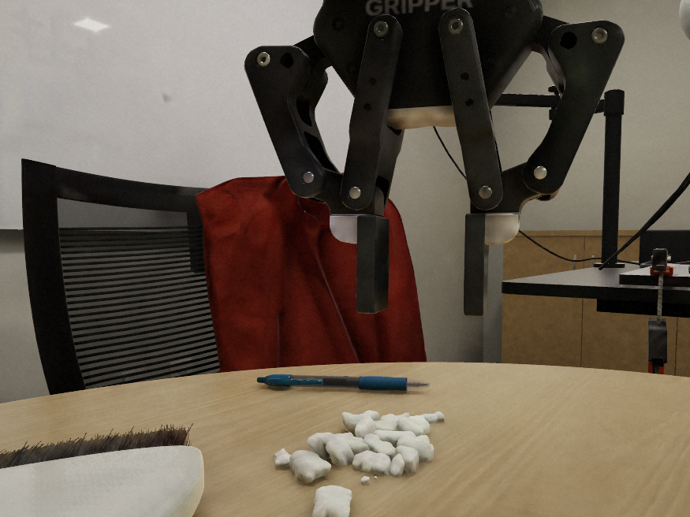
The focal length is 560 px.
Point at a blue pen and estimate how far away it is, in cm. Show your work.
Location: (328, 382)
Endpoints: (257, 381), (429, 384)
Size in pixels = √((429 − 257)² + (384 − 381)²) = 172 px
Real size ≈ 14.4 cm
Depth = focal length × real size ÷ size in pixels = 560 × 14.4 ÷ 172 = 46.9 cm
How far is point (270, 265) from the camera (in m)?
0.714
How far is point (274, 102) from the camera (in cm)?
20.9
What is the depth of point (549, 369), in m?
0.533
